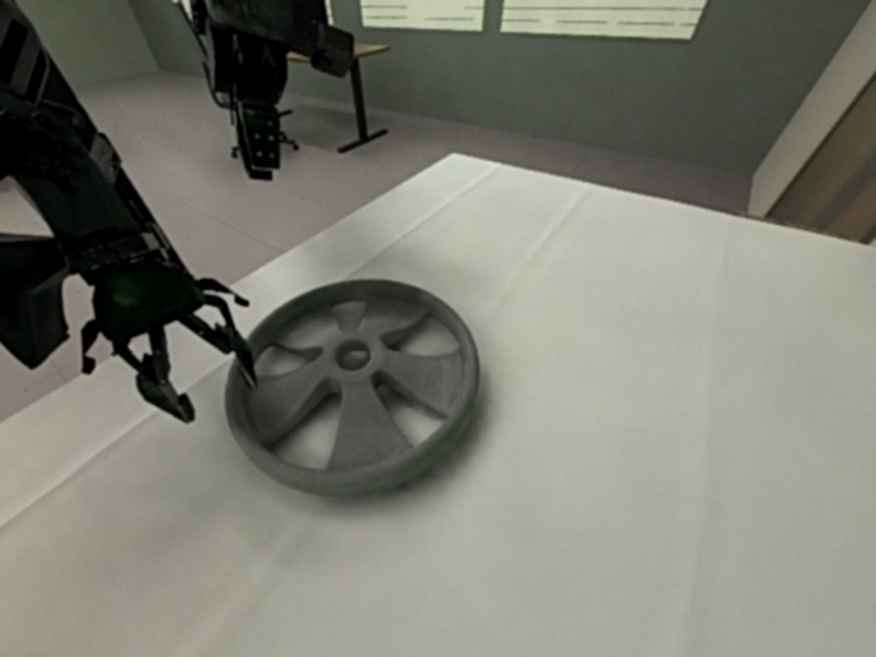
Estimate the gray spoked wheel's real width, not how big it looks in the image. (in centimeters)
~27.6 cm

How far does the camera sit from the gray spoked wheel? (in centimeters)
~39.7 cm

